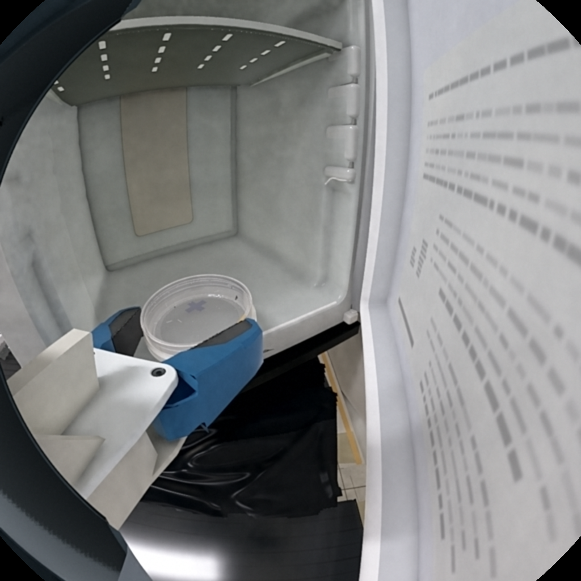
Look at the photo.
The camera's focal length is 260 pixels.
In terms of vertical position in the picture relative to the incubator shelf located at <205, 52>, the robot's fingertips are further down.
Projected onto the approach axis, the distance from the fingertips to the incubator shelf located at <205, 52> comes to 51 millimeters.
